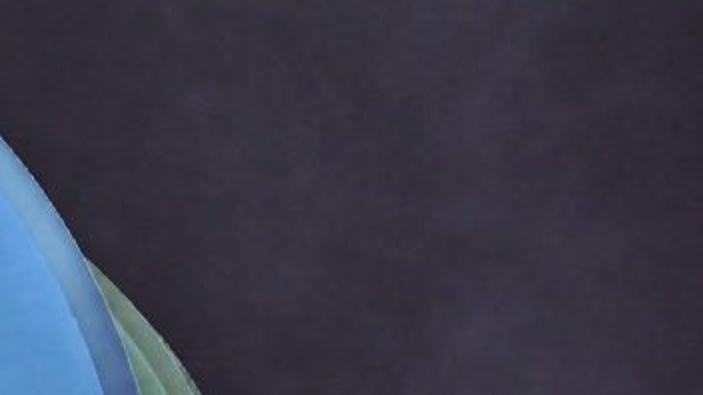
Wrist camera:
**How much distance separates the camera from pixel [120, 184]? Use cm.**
28 cm.

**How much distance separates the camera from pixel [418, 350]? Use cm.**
27 cm.

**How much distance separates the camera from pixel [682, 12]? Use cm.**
28 cm.

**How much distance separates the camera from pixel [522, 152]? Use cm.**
28 cm.

